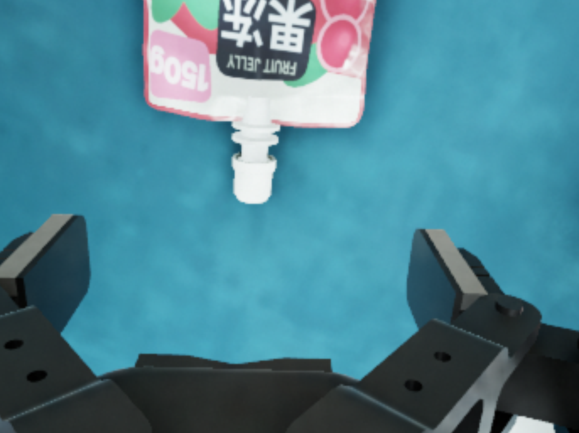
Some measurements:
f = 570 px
Projected onto the approach axis, the distance from the fingertips to the spot at pixel (254, 42) comes to 65 millimetres.
